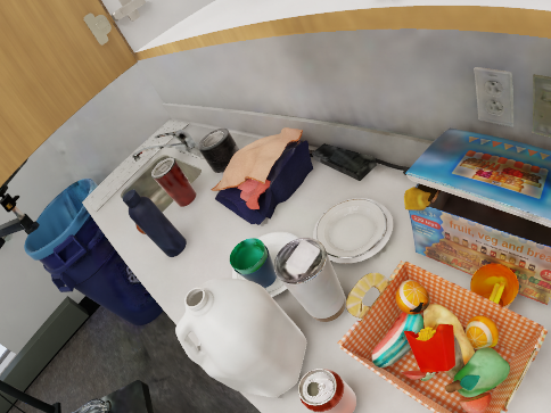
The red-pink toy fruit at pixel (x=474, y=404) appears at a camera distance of 372mm.
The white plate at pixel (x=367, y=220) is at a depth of 749mm.
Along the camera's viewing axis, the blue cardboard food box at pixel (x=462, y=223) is 480mm out.
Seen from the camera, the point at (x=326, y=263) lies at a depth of 530mm.
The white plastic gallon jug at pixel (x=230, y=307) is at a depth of 468mm.
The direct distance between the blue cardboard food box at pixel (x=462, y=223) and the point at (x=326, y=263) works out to 222mm.
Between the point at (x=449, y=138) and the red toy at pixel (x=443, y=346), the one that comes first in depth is the red toy at pixel (x=443, y=346).
